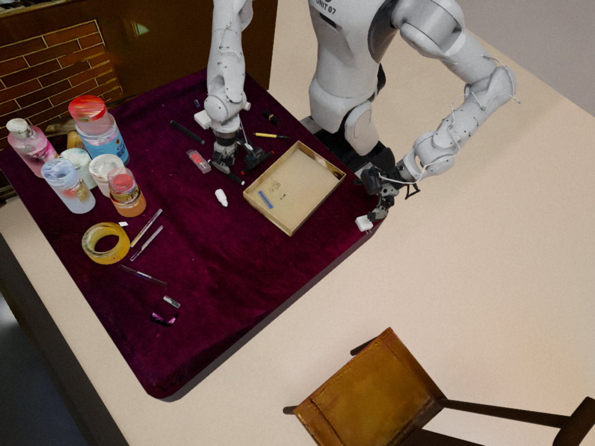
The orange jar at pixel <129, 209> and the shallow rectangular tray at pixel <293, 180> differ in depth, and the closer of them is the orange jar.
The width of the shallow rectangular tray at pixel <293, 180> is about nine inches.
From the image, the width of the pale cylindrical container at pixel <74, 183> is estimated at three inches.
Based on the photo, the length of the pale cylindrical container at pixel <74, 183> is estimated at seven inches.
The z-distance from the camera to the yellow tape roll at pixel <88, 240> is thirty-seven inches.
